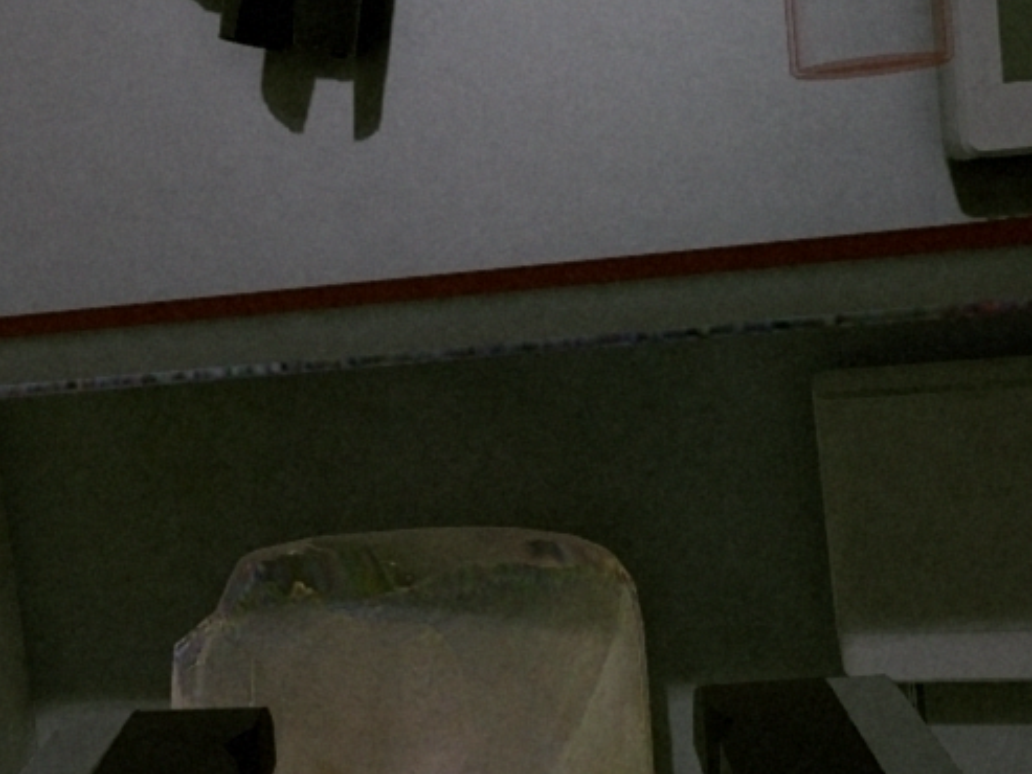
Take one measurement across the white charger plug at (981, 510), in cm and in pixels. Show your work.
Physical size ≈ 5.9 cm
Endpoints: (966, 359), (998, 681)
Apparent size = √((998 - 966)² + (681 - 359)²) = 324 px
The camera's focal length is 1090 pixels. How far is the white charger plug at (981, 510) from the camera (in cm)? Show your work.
Distance from the camera = focal length × physical size / apparent size = 1090 × 5.9 / 324 = 19.8 cm
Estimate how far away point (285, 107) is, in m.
0.225
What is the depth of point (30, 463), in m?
0.271
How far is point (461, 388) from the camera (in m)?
0.250
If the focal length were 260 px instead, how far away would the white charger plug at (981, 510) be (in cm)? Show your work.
Distance from the camera = focal length × physical size / apparent size = 260 × 5.9 / 324 = 4.7 cm
